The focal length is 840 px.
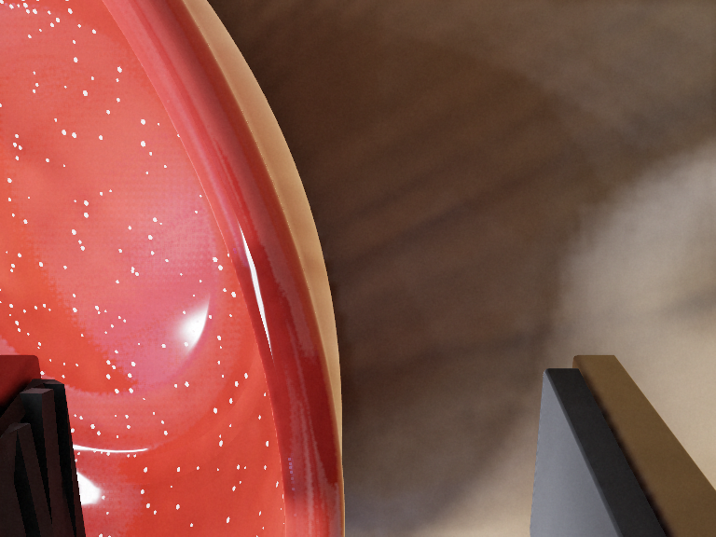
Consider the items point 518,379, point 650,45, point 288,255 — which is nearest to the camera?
point 288,255

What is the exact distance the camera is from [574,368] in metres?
0.08

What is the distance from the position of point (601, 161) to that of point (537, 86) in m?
0.01

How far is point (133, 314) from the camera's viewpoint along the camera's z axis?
0.494 ft

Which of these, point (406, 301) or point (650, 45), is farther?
point (406, 301)

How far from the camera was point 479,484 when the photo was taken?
5.31 inches

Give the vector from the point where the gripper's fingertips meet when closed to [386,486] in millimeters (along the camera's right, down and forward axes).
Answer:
(10, 19, 62)

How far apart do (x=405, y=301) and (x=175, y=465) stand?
54 mm

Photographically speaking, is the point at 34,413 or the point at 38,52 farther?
the point at 38,52

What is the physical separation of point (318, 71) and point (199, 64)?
6.1cm

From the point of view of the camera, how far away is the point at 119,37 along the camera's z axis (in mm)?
130

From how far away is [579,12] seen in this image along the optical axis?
0.10 meters

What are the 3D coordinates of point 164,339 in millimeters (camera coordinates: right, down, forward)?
(-34, 13, 149)

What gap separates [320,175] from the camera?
129 millimetres

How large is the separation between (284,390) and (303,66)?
6.8cm

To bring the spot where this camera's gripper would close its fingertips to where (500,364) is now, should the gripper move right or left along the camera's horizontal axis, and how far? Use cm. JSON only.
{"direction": "right", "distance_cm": 2.6}

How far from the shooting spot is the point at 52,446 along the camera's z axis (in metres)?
0.07

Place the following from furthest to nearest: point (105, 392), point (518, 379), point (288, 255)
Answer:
point (105, 392), point (518, 379), point (288, 255)

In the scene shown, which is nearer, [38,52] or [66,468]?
[66,468]

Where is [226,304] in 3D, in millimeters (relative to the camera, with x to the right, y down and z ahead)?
(-22, 6, 140)

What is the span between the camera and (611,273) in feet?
0.38

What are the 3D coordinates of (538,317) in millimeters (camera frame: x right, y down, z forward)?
(26, 7, 121)

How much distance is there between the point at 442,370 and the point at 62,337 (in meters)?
0.07

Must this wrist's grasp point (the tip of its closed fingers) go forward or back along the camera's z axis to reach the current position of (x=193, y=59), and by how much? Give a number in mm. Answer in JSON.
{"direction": "back", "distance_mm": 17}

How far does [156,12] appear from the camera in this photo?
6.3 cm

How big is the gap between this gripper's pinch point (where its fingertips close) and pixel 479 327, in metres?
0.05

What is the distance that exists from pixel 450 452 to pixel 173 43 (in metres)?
0.09
